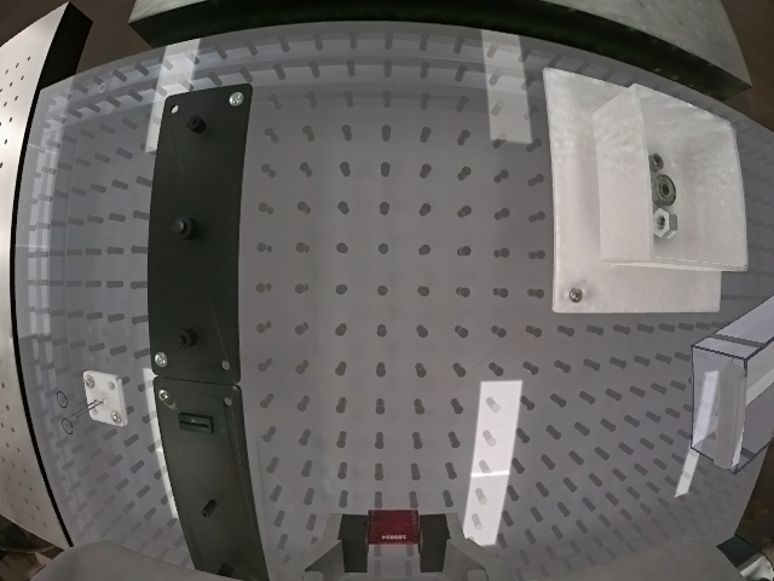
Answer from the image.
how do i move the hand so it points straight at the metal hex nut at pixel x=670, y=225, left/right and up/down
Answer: Right: 191 millimetres and up: 128 millimetres.
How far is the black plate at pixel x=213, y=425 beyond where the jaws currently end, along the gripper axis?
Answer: Around 94 millimetres.
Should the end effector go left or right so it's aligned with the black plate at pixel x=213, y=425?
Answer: Left.
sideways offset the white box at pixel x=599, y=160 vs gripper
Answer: Right: 141 millimetres.
